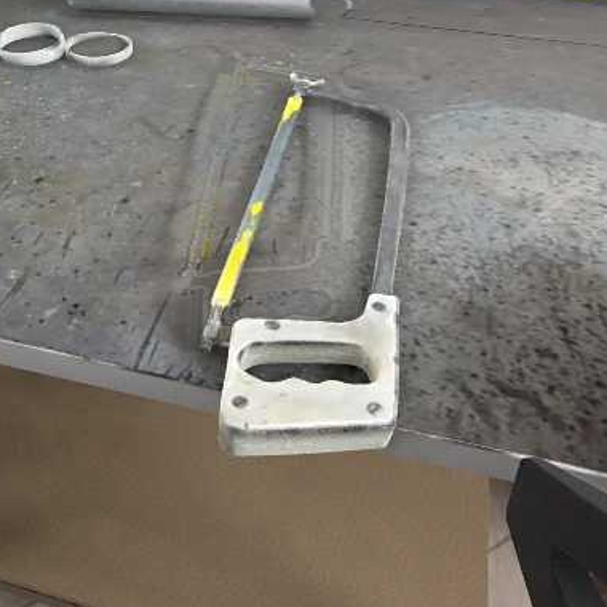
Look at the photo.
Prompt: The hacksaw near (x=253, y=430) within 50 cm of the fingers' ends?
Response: Yes.

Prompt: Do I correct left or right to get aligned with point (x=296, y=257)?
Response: Right.

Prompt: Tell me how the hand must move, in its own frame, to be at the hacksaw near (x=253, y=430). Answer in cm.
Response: Right by 2.1 cm; down by 15.0 cm; forward by 20.0 cm.

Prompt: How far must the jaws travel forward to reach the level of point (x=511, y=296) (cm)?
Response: 33.4 cm.

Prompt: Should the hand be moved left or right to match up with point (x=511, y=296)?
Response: Right.

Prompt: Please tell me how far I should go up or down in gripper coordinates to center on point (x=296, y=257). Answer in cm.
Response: Down by 12.5 cm.

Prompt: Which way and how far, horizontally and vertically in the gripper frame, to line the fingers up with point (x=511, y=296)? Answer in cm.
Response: Right by 21.6 cm; down by 13.7 cm.

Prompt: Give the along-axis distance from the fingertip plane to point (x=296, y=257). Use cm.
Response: 37.4 cm.

